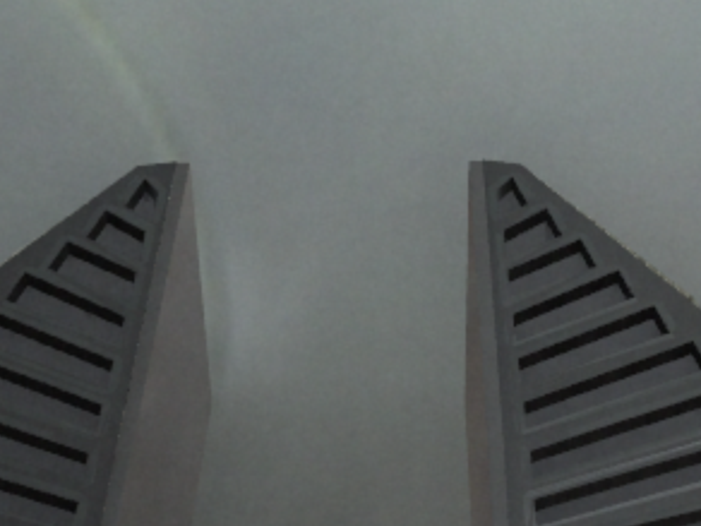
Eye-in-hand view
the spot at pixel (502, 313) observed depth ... 13.3 cm
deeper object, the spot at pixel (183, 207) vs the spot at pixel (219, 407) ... the spot at pixel (219, 407)
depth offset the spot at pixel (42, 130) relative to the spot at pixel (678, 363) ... 5.9 cm
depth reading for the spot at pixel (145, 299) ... 13.6 cm
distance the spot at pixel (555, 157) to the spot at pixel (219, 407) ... 4.5 cm
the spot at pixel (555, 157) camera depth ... 19.0 cm
